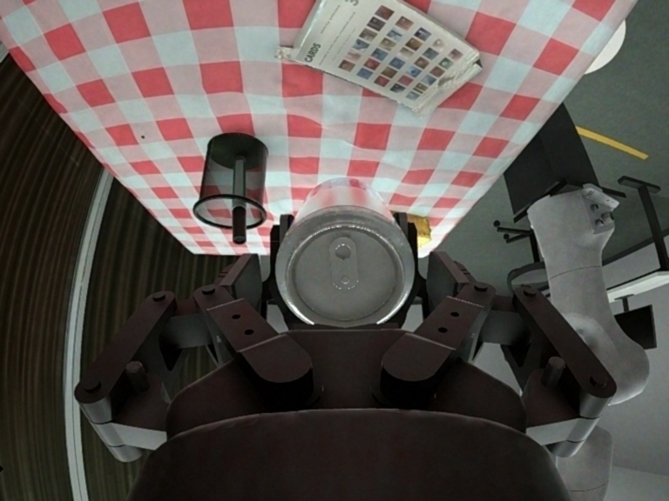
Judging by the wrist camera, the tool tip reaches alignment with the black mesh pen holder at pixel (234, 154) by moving up.
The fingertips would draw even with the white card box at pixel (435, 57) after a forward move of fourteen centimetres.
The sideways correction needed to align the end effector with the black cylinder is ten centimetres to the left.
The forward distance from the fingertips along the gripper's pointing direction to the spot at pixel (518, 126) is twenty-two centimetres.
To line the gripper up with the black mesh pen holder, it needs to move twelve centimetres to the left.
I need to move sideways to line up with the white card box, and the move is eight centimetres to the right.
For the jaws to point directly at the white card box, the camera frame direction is up.
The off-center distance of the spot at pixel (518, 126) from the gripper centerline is twenty-two centimetres to the right.
